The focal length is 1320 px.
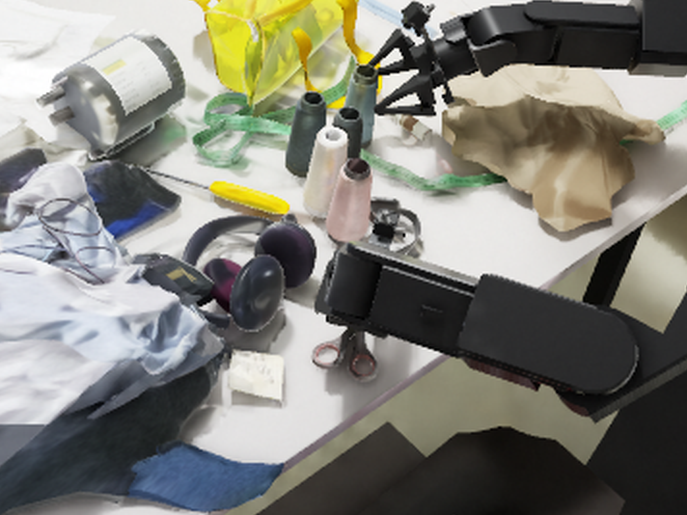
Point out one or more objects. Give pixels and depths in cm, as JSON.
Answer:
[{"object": "dark blue-grey garment", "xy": [145, 469], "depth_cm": 139.9}, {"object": "headphones", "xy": [240, 298], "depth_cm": 150.4}]

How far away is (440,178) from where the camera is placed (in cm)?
176.3

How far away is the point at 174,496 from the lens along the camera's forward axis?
139.0cm

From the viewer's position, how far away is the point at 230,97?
1.820 metres

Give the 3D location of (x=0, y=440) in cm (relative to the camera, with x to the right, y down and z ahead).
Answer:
(-33.3, 17.8, 129.1)

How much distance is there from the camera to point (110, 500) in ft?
4.554

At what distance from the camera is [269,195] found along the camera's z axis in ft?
5.510

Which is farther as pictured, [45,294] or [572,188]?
[572,188]

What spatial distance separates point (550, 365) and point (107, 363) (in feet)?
1.486

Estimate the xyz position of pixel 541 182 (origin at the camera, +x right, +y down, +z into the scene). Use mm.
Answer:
(265, -101, 1755)

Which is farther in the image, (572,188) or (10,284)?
(572,188)

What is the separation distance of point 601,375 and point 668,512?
0.946m

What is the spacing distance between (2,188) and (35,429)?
1.105 ft

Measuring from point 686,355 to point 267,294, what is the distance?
0.519 m

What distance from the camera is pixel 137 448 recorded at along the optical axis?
1412 mm

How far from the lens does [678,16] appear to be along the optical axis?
1703 mm

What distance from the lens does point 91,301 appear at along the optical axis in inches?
54.57
